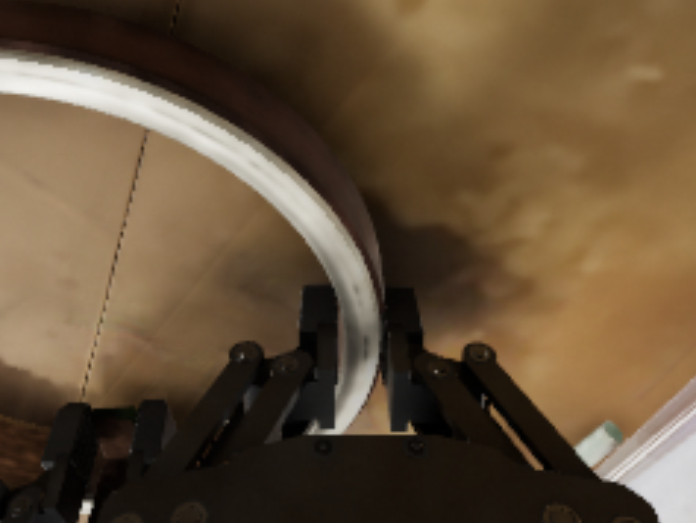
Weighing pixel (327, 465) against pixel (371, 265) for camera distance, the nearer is pixel (327, 465).
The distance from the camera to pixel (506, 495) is 120mm.
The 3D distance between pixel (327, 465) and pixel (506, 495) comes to 30mm.
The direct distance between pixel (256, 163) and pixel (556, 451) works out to 77mm.
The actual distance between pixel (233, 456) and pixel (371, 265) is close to 49mm.
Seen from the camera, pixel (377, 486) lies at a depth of 120mm.
